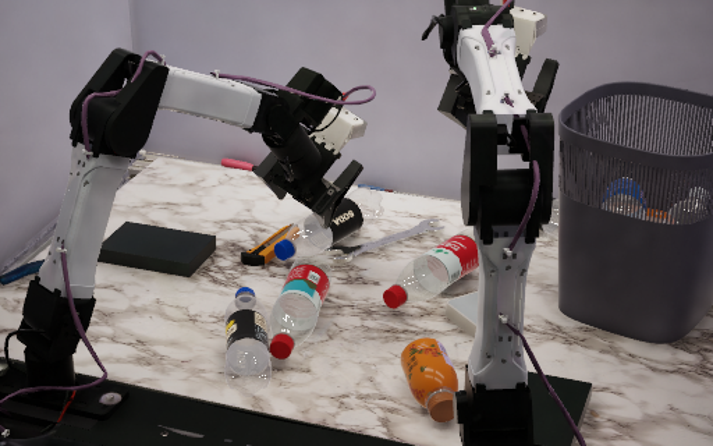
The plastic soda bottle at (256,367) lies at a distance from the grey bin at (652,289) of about 0.56 m.
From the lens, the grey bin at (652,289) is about 1.91 m away.
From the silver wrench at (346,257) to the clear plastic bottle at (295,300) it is 0.25 m.
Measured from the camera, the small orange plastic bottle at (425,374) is 1.77 m away.
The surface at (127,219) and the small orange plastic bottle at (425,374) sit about 0.74 m from each other.
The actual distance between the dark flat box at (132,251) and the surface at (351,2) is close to 0.57 m.
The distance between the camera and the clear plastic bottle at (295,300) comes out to 1.93 m.
